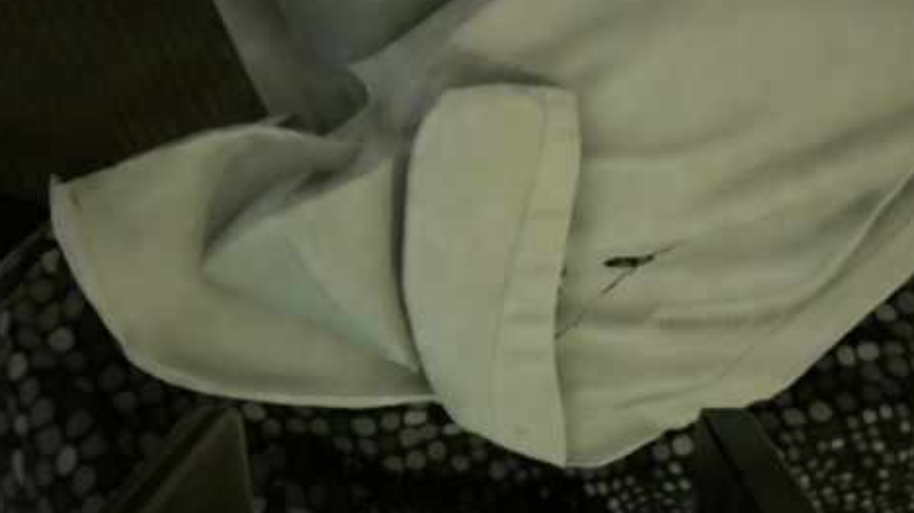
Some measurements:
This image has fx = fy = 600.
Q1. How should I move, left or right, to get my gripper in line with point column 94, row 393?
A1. Looks like left.

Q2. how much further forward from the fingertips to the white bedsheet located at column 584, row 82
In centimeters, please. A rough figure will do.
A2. 12cm forward.

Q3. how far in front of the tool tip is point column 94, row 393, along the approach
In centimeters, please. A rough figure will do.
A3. About 11cm along the axis.

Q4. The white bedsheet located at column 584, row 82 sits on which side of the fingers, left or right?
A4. Looks like right.

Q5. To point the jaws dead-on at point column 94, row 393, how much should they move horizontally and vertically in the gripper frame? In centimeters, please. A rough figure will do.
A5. Move 14cm left and 6cm down.

